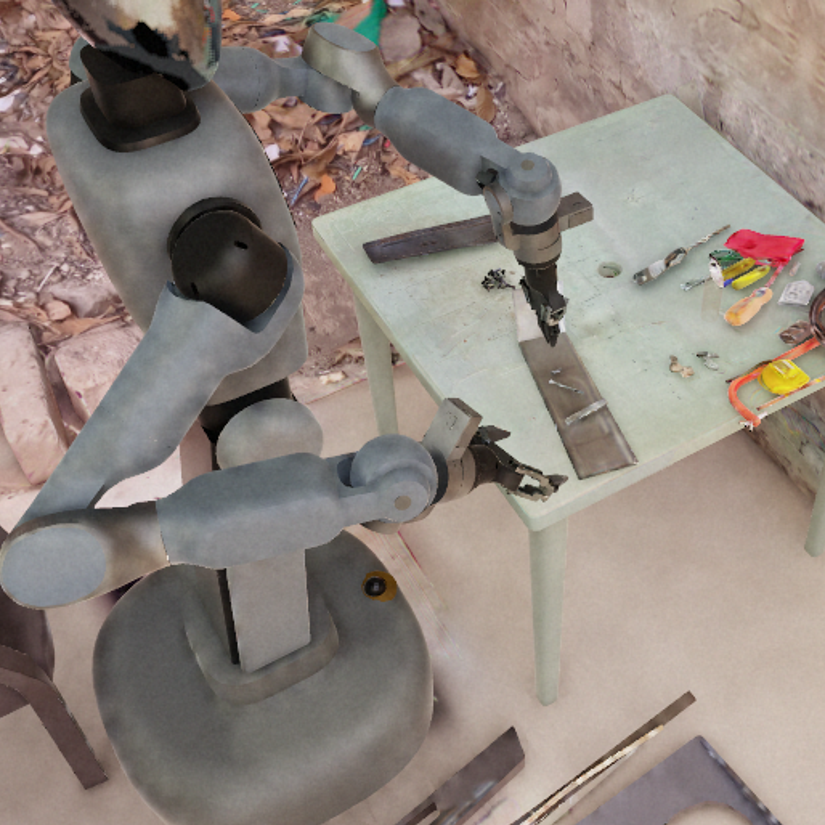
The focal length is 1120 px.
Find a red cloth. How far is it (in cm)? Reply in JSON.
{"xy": [759, 252], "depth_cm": 199.8}
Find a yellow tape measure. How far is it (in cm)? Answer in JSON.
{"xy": [784, 379], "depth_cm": 178.5}
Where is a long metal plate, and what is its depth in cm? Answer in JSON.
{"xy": [426, 236], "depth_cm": 204.0}
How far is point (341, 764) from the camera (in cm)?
187.5
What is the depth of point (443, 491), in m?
1.267
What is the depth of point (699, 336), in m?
1.883
